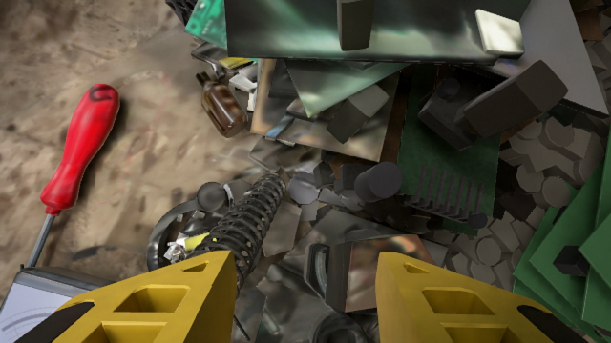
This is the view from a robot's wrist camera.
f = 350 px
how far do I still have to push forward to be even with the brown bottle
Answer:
Approximately 8.3 inches.
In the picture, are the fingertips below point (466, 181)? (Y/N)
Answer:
Y.
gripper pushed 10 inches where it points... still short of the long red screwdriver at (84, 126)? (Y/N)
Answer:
N.
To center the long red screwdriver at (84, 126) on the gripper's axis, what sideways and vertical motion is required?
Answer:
Left 7.0 inches / down 1.6 inches.
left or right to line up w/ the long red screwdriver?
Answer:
Left.
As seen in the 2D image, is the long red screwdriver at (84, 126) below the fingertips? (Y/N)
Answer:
N.
